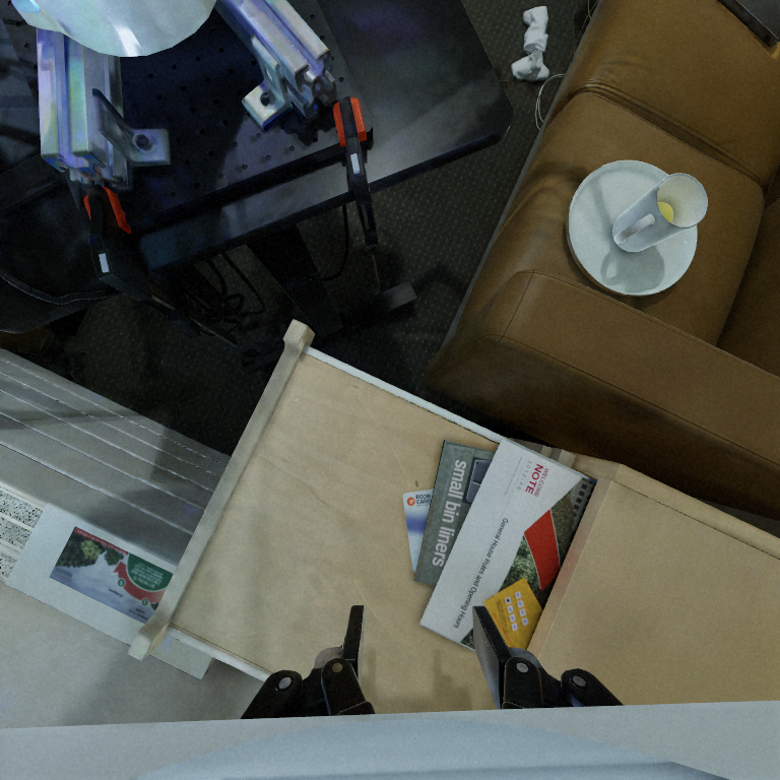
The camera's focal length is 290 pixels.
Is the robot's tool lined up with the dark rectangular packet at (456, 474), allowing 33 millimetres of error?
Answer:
No
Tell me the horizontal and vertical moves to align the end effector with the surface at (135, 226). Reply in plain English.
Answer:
Roughly 270 millimetres left and 301 millimetres up.
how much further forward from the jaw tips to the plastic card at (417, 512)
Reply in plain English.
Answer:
165 millimetres.
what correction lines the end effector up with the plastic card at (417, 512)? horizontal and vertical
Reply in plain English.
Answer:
Shift it 16 millimetres right and 6 millimetres up.
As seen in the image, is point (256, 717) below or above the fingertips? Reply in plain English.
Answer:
Point (256, 717) appears below the fingertips in the image.
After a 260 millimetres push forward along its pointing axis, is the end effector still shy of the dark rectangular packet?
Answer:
No
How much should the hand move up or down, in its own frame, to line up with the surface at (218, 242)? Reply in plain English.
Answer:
Nudge it 291 millimetres up.
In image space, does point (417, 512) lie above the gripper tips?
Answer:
Yes.
